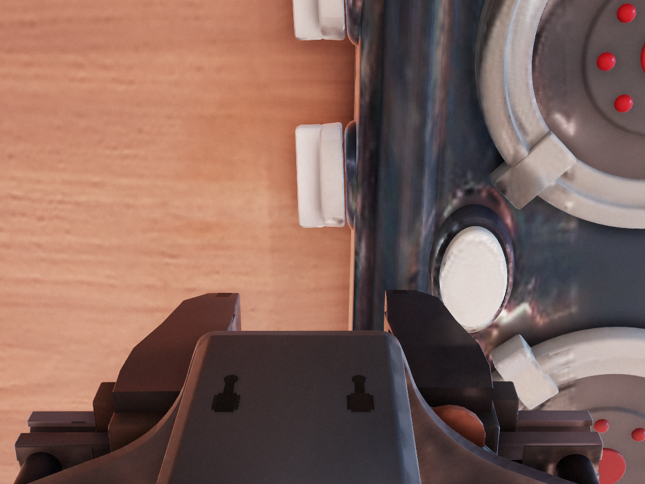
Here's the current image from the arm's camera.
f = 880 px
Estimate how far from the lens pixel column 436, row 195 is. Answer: The camera is 209 mm from pixel column 436, row 195.
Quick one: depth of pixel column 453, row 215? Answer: Maybe 210 mm.
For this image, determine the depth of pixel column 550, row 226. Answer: It's about 212 mm away.
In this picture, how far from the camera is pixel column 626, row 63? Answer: Looks like 189 mm.
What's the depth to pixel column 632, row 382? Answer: Somewhere near 226 mm.
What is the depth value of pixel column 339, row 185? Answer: Estimated at 214 mm.
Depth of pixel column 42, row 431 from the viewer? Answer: Maybe 158 mm.
